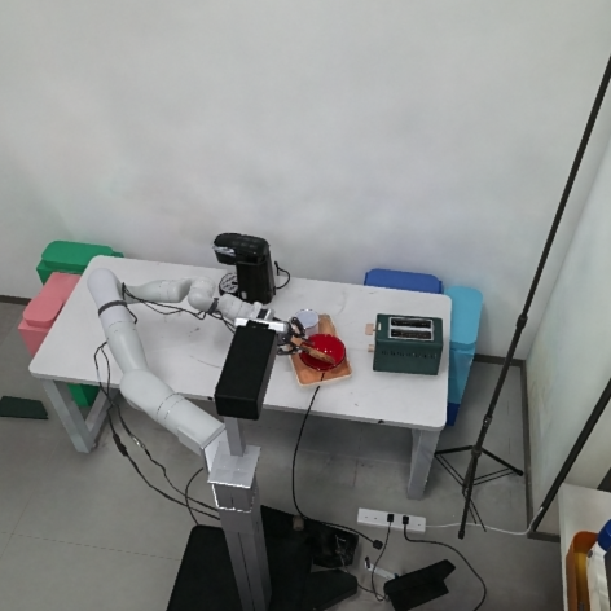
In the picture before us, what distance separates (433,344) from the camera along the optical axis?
6.814ft

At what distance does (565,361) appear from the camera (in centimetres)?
220.8

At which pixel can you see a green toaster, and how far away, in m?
(401, 351), 2.109 m

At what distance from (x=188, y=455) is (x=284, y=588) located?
71.7 centimetres

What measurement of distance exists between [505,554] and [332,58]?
178.0 centimetres

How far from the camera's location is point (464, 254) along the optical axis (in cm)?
250.3

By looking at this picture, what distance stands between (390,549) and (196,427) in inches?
40.83

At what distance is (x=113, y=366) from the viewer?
2.237 metres

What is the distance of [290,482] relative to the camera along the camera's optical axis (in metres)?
2.503

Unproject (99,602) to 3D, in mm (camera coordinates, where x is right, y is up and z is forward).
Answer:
(-700, -1008, 2195)

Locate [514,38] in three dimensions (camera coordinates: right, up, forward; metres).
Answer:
(0.603, 0.767, 1.919)

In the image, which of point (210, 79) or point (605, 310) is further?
point (210, 79)

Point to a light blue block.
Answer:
(460, 339)

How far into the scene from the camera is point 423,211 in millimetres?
2399

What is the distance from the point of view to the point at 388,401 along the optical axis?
6.944 ft

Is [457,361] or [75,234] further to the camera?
[75,234]

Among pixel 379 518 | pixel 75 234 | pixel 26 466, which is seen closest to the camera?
pixel 379 518

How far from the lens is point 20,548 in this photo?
7.669 ft

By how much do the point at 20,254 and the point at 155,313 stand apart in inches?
36.60

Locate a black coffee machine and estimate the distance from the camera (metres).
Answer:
(259, 260), 2.290 metres
